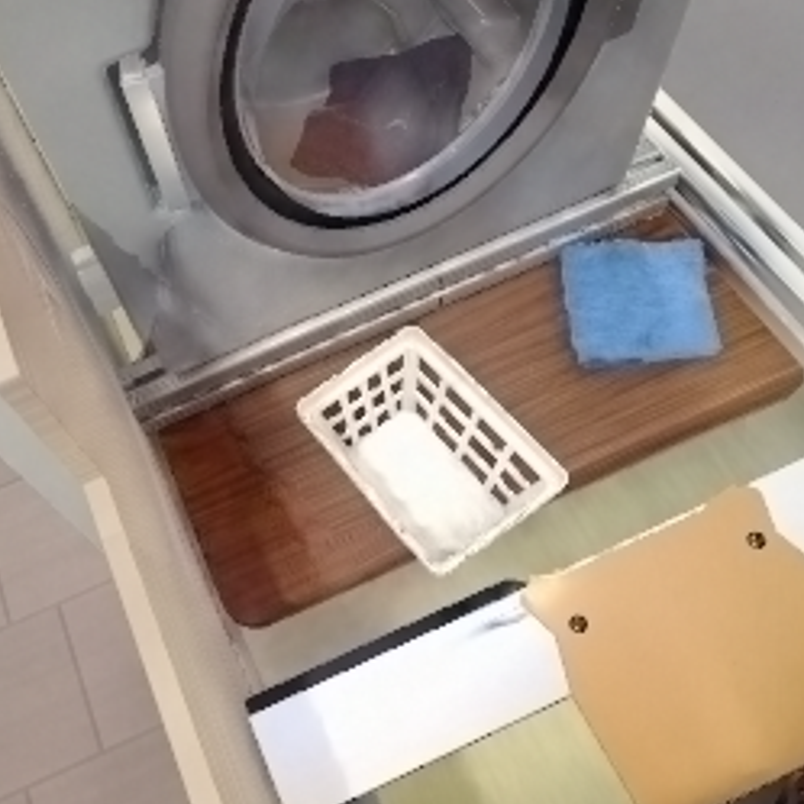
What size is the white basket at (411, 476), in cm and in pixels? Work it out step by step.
Actual size ≈ 14.9 cm
Edges: (359, 358), (505, 532)
Size in pixels = √((505 − 359)² + (532 − 358)²) = 227 px
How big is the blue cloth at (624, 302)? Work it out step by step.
Actual size ≈ 10.0 cm
Edges: (565, 309), (706, 293)
Size in pixels = √((706 − 565)² + (309 − 293)²) = 142 px
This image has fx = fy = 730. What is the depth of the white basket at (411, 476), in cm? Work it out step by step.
Depth = focal length × actual size / size in pixels = 730 × 14.9 / 227 = 47.9 cm
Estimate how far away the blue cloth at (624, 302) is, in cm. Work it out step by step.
Depth = focal length × actual size / size in pixels = 730 × 10.0 / 142 = 51.4 cm
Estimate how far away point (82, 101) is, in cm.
32.8
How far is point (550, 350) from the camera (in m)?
0.538
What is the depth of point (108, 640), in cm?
139.5
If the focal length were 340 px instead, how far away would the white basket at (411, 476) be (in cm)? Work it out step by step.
Depth = focal length × actual size / size in pixels = 340 × 14.9 / 227 = 22.3 cm
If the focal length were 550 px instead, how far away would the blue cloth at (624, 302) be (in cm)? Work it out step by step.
Depth = focal length × actual size / size in pixels = 550 × 10.0 / 142 = 38.7 cm
